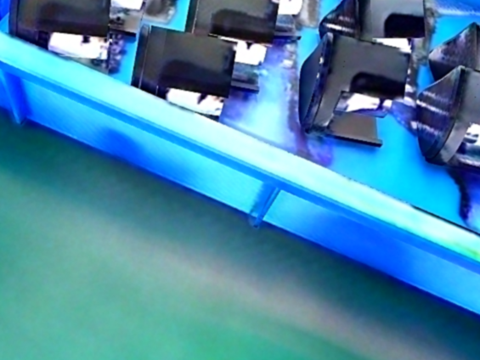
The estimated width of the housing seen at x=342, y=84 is 7 centimeters.
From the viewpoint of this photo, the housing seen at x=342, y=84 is 32 centimeters away.
